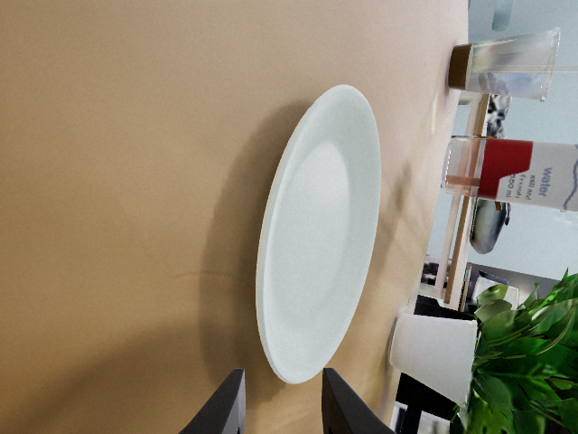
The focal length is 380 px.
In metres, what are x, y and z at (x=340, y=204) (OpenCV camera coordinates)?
(0.031, -0.007, 0.234)

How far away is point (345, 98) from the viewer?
18.5 cm

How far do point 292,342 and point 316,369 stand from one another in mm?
29

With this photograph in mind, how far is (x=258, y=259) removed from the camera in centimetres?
14.0

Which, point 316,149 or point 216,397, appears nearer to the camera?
point 216,397

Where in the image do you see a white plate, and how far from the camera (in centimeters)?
(303, 227), 19.3 centimeters

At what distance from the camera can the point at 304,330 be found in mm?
212

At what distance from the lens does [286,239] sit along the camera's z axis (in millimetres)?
179

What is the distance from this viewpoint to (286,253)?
7.13 inches

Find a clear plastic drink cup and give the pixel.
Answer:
[471,68]

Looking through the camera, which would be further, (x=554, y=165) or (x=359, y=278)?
(x=554, y=165)

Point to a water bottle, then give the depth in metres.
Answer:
[554, 177], 0.344 metres

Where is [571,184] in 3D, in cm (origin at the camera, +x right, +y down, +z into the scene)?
(25.0, -2.8, 34.0)

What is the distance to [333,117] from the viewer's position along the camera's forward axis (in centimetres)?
18.9

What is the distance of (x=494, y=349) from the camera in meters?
0.445

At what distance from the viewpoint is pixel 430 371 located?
44.5 cm

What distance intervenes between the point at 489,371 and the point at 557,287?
0.133 m

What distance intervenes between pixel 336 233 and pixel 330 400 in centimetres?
15.1

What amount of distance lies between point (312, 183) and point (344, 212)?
5.7 cm

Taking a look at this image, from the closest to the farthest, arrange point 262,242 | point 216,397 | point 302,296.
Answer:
point 216,397 → point 262,242 → point 302,296
